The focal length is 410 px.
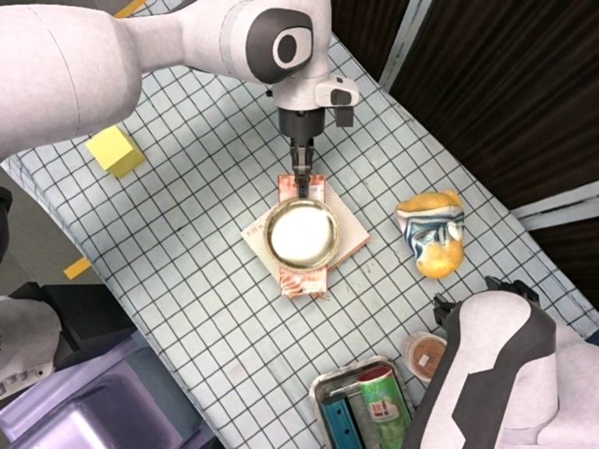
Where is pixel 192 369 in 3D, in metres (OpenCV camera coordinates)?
(-0.211, 0.287, 0.805)

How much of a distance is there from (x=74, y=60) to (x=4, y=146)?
87mm

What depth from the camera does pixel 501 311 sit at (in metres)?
0.390

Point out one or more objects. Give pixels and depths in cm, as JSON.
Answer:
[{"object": "clear plastic jar", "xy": [410, 338], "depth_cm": 78.3}, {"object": "yellow plush toy", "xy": [439, 243], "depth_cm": 74.2}, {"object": "dark teal block", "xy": [339, 418], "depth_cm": 74.4}, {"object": "round metal plate", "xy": [294, 240], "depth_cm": 73.7}, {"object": "yellow block", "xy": [127, 157], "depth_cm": 81.2}, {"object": "green can", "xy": [397, 426], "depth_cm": 72.3}]

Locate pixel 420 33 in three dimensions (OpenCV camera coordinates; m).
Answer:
(0.271, -0.430, 0.920)

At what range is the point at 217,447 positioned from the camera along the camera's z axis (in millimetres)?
1037

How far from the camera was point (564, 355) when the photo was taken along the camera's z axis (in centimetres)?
43.6

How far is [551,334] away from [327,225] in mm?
418

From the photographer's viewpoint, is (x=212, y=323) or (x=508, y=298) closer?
(x=508, y=298)

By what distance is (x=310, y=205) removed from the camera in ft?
2.440

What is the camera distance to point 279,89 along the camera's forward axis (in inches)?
23.35

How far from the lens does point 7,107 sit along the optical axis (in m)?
0.297

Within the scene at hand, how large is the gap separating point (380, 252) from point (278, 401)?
355 mm

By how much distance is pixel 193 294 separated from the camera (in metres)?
0.826

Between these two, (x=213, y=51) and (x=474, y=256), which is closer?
(x=213, y=51)

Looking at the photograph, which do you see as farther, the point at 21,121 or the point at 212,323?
the point at 212,323

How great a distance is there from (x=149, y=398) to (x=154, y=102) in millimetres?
681

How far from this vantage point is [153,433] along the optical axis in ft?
2.988
